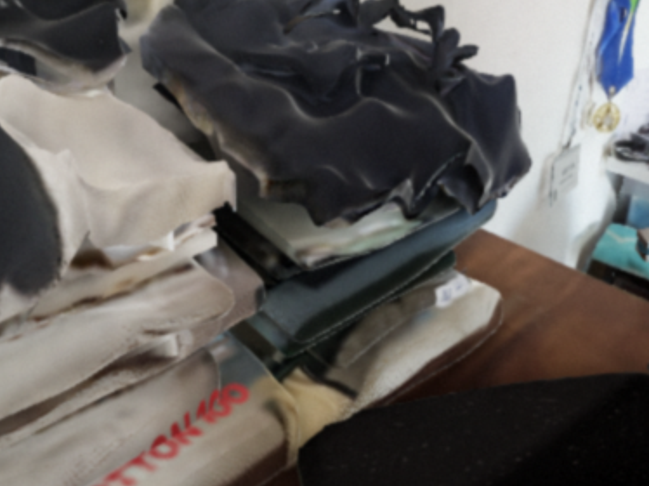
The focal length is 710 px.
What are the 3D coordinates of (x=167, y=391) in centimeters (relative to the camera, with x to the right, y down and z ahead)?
(-8.6, 8.2, 40.5)

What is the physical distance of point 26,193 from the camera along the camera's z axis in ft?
0.884

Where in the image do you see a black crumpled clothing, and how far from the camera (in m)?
(386, 134), 0.427 m

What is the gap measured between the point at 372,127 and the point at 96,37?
0.513ft

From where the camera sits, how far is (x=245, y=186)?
1.299 ft

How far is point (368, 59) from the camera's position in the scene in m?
0.457

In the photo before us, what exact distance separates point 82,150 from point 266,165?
3.69 inches

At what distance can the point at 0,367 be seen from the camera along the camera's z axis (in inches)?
11.74

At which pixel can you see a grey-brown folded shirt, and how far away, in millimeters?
[448,287], 556 millimeters

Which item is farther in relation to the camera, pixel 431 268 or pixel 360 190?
pixel 431 268

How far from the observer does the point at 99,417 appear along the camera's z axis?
1.254 ft

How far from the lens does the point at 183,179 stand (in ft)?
1.073

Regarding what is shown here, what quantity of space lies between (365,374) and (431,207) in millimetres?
127

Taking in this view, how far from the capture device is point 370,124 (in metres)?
0.420

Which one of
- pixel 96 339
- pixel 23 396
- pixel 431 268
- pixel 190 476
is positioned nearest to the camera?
pixel 23 396

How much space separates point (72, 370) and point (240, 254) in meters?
0.172

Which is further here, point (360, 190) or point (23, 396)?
point (360, 190)

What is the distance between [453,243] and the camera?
21.28 inches

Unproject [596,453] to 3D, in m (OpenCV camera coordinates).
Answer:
(0.174, 0.135, 0.440)
